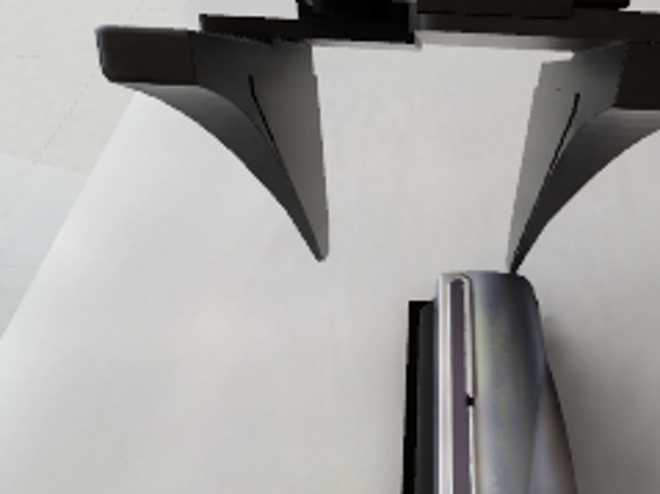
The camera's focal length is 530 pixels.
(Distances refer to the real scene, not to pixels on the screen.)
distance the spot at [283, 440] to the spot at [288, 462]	1 centimetre
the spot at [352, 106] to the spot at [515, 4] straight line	26 centimetres
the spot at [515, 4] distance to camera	10 centimetres
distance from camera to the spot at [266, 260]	28 centimetres
